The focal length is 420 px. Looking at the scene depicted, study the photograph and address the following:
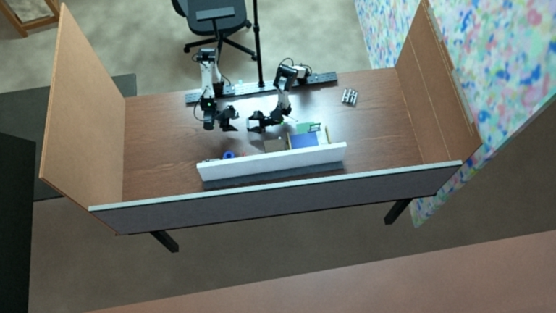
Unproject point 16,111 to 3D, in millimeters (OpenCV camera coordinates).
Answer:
(-1567, -267, 2492)

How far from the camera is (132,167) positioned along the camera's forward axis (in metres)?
2.318

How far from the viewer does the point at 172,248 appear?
2755 millimetres

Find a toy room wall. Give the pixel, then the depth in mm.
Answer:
(254, 172), 2263 mm

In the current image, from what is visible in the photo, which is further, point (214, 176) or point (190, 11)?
point (190, 11)

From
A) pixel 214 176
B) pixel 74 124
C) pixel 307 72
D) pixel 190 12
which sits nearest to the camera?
pixel 74 124

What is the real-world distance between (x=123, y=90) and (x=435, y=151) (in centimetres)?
184.4

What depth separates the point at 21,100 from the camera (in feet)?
8.290

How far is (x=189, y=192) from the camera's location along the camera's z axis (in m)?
2.250

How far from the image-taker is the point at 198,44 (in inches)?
137.81

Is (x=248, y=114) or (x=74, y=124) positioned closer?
(x=74, y=124)

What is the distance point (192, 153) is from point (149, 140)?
27.3cm

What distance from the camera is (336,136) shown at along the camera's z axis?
93.94 inches

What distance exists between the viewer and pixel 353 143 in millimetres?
2367

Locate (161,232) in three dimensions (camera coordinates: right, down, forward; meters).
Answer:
(-0.686, 0.444, 2.441)

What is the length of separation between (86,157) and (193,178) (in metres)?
0.597

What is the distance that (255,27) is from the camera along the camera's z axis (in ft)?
6.786

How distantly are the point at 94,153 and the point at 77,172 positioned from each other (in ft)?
0.707
